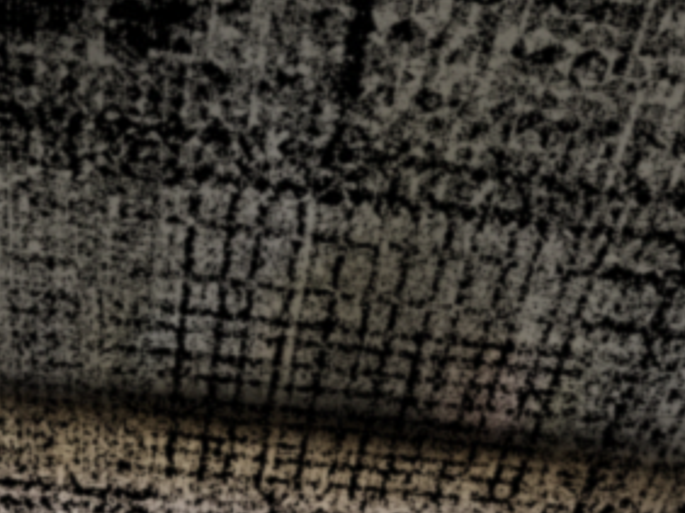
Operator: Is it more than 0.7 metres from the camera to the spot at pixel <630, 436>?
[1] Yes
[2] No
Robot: 1
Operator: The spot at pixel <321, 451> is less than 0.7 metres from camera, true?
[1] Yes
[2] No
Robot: 2
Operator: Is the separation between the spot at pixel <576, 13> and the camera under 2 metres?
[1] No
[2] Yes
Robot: 2
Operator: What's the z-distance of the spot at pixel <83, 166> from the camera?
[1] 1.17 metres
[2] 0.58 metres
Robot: 1
